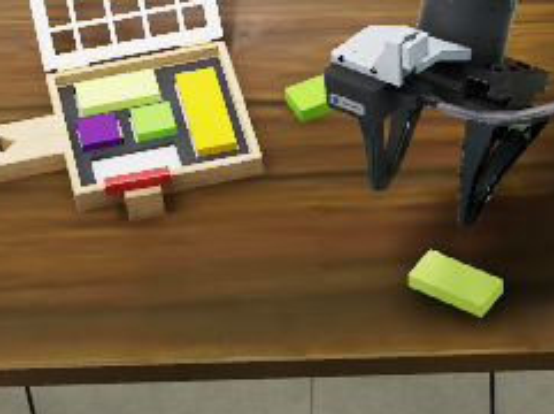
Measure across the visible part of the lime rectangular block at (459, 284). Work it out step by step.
True span ≈ 5.8 cm
Endpoints: (416, 266), (496, 300)
Span in the image = sqrt((496 - 416)^2 + (300 - 266)^2) = 87 px
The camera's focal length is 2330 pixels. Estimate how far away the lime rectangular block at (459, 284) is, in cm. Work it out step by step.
Distance = focal length * true span / span in the image = 2330 * 5.8 / 87 = 155.3 cm
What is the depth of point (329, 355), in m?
1.47
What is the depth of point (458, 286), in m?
1.50
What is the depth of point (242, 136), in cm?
160.3
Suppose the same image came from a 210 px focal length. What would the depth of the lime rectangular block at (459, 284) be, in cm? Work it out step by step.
Distance = focal length * true span / span in the image = 210 * 5.8 / 87 = 14.0 cm
